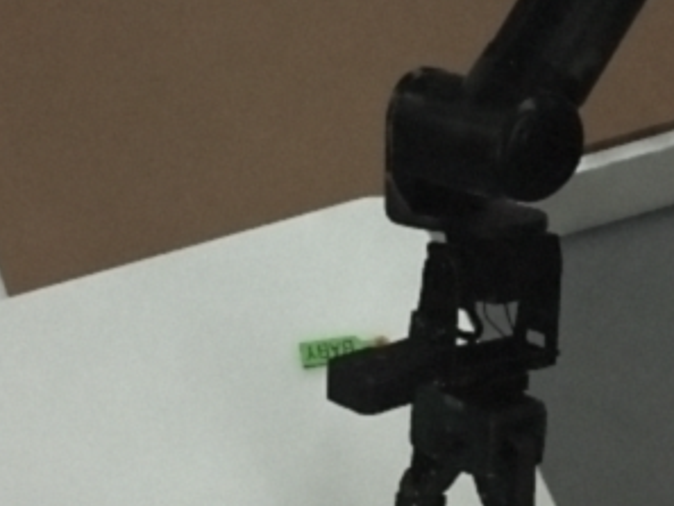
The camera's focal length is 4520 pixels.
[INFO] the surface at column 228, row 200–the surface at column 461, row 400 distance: 1.30 m
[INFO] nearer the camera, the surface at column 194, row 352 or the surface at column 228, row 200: the surface at column 194, row 352
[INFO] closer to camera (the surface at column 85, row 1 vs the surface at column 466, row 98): the surface at column 466, row 98
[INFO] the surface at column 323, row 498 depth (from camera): 3.27 m
